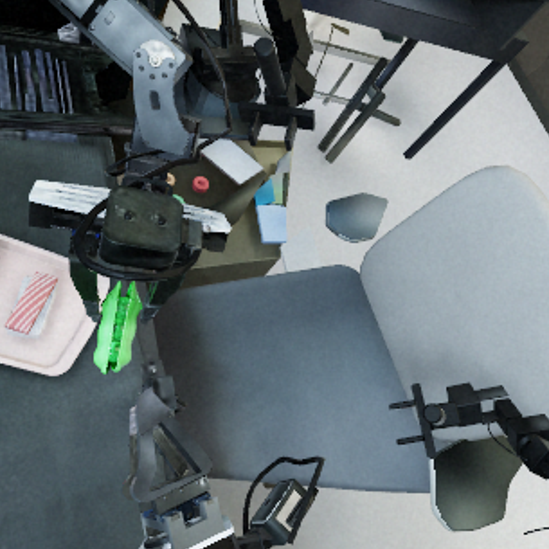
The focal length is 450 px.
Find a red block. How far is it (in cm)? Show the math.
Position in the image: (31, 296)
Opposite edges: (16, 330), (47, 273)
Size in pixels = √((47 - 16)² + (330 - 273)²) = 65 px
Actual size ≈ 7.7 cm
Depth = focal length · actual size / size in pixels = 450 · 7.7 / 65 = 53.3 cm
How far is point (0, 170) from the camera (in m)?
0.62
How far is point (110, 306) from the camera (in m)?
0.41
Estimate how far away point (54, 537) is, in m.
0.48
